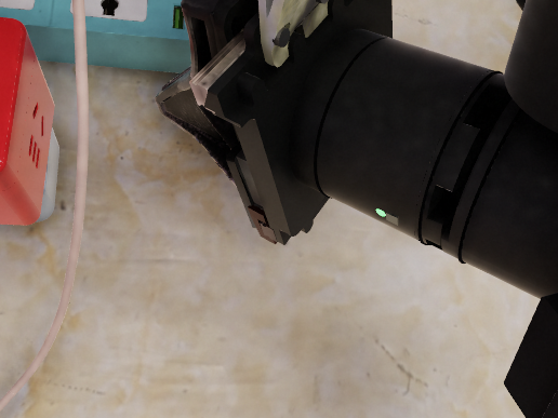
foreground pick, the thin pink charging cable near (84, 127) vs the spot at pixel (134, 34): The thin pink charging cable near (84, 127).
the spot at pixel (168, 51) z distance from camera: 30 cm.
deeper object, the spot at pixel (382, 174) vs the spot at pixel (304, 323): The spot at pixel (304, 323).
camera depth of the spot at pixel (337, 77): 18 cm.
